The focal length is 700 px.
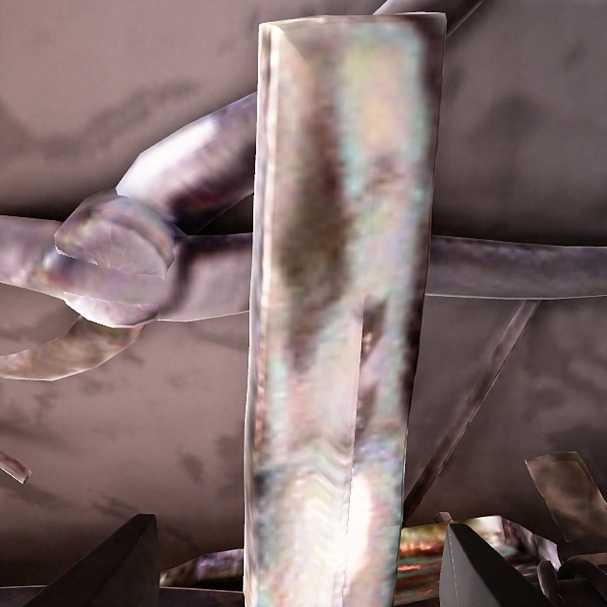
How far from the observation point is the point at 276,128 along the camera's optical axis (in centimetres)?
8.3

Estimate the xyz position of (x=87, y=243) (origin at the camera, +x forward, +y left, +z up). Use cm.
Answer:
(11.1, 3.4, 0.9)

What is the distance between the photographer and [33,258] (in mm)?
112

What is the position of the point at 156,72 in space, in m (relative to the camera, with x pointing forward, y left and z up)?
(0.109, 0.023, 0.036)

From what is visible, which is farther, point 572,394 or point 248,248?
point 572,394

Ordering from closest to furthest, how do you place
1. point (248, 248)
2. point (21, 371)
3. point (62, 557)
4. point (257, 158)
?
1. point (257, 158)
2. point (248, 248)
3. point (21, 371)
4. point (62, 557)

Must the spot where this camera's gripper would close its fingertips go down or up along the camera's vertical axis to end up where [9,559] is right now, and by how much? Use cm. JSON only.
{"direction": "down", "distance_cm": 2.1}

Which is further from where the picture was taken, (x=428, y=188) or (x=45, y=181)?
(x=45, y=181)

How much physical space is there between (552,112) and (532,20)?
1.5 centimetres

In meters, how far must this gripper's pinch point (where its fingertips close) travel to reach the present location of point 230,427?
0.038

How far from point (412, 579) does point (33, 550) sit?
0.285ft

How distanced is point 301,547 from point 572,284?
62 mm

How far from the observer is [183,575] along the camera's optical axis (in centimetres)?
15.3

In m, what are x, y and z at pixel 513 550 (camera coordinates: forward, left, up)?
(0.146, -0.044, -0.051)

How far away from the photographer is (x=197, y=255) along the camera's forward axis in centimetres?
11.3

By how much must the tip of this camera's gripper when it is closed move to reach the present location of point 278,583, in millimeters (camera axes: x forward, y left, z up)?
(3, 4, -7)

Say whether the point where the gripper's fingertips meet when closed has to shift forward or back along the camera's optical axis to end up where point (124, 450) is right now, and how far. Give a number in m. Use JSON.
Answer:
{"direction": "forward", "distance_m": 0.037}

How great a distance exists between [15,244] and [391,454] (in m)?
0.068

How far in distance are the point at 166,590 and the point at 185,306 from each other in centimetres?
6.1

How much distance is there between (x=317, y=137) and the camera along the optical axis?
3.33 inches

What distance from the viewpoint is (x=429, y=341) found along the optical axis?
0.440 ft

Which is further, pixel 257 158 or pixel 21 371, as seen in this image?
pixel 21 371

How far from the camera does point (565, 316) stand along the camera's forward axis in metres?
0.131

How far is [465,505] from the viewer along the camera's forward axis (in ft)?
0.512

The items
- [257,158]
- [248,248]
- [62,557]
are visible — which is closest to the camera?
[257,158]

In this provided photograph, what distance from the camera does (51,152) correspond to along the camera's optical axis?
116 mm
